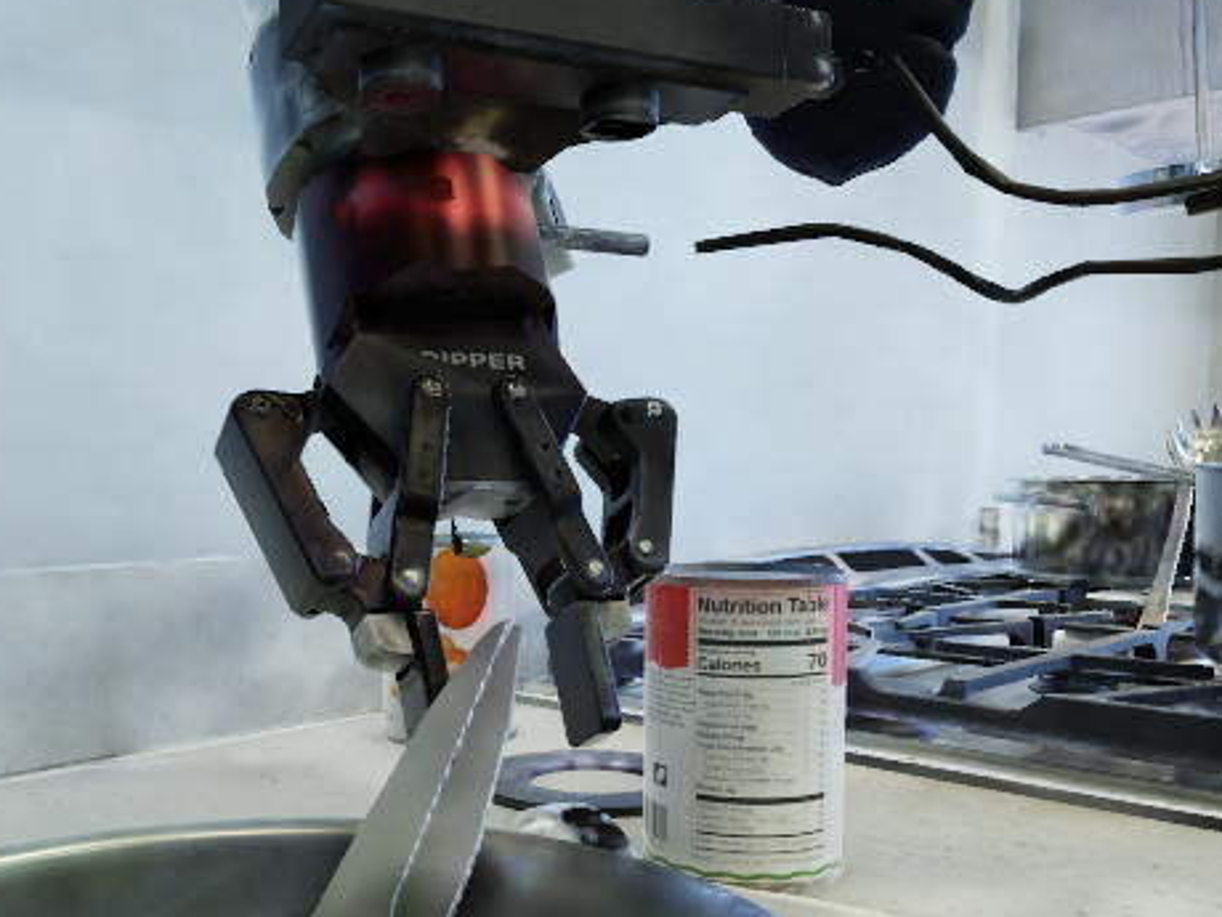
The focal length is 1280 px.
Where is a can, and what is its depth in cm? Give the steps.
Position in the image: (787, 623)
Edges: (645, 724), (844, 728)
Size in the image = sqrt((844 - 645)^2 + (728 - 724)^2) = 199 px
True size ≈ 7.1 cm
Depth = focal length * true size / size in the image = 1280 * 7.1 / 199 = 45.7 cm
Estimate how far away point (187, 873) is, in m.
0.267
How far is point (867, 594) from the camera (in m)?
1.048
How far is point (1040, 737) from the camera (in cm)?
58.3
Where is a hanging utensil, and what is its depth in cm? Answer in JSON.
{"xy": [1204, 104], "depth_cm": 118.2}
